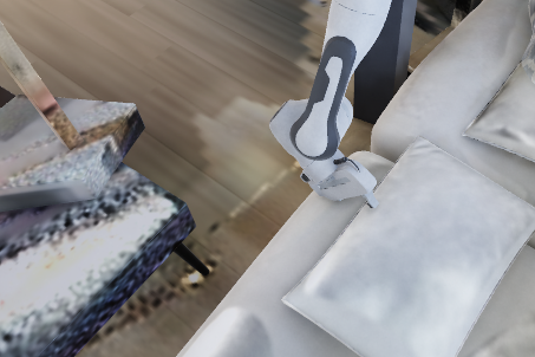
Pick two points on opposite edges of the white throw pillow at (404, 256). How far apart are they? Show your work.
Real size ≈ 31.7 cm
Endpoints: (350, 221), (484, 307)
Apparent size = sqrt((484 - 350)^2 + (307 - 221)^2) = 159 px
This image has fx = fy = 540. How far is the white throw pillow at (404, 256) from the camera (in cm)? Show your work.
Depth = focal length * real size / apparent size = 540 * 31.7 / 159 = 107.7 cm
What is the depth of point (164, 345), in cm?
147.0
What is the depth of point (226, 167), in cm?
183.6
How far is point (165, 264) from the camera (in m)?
1.618
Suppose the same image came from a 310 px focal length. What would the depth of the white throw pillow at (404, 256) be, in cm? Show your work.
Depth = focal length * real size / apparent size = 310 * 31.7 / 159 = 61.8 cm
